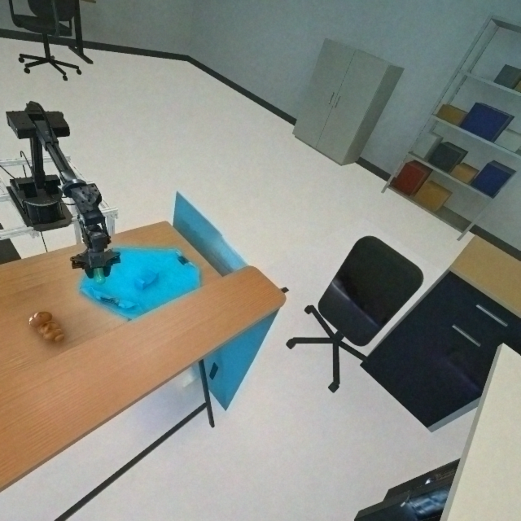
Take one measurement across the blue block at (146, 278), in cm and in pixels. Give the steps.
Actual size ≈ 6.6 cm
Opposite edges: (136, 285), (157, 271)
Apparent size = √((157 - 136)² + (285 - 271)²) = 25 px
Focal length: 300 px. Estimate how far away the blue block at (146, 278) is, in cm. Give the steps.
Depth = focal length · actual size / apparent size = 300 · 6.6 / 25 = 79.2 cm
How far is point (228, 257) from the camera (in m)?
0.993
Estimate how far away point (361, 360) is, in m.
1.697
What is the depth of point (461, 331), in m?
1.276
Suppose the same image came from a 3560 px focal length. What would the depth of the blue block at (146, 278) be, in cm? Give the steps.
Depth = focal length · actual size / apparent size = 3560 · 6.6 / 25 = 939.8 cm
